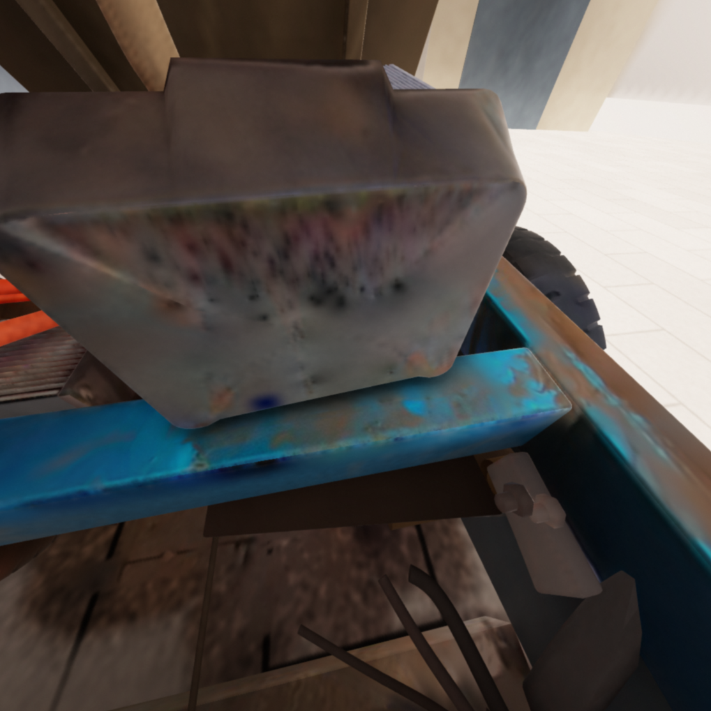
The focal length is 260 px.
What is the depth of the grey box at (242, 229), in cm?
6.7
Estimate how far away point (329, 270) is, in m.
0.083
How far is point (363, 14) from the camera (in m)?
0.536
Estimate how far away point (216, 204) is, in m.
0.063
